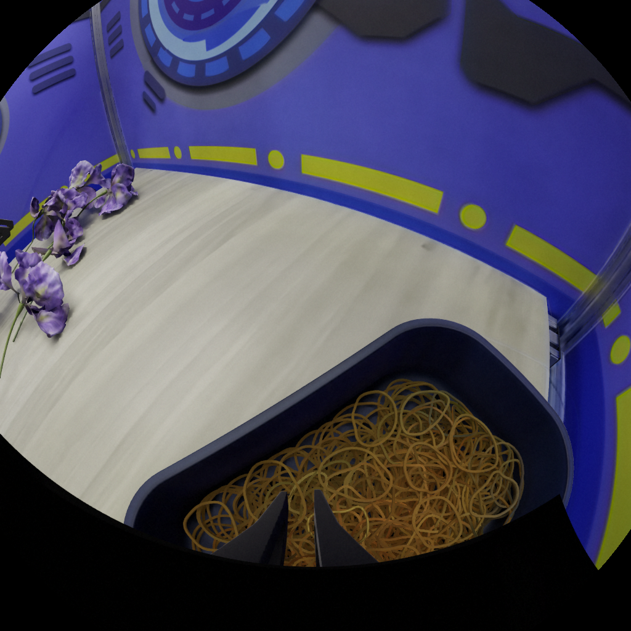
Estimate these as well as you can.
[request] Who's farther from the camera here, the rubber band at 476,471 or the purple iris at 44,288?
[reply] the purple iris
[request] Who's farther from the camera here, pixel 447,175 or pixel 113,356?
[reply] pixel 447,175
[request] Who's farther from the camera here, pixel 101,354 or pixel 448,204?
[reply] pixel 448,204
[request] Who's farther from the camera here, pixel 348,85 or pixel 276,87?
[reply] pixel 276,87
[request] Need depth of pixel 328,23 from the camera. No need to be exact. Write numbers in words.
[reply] seven inches
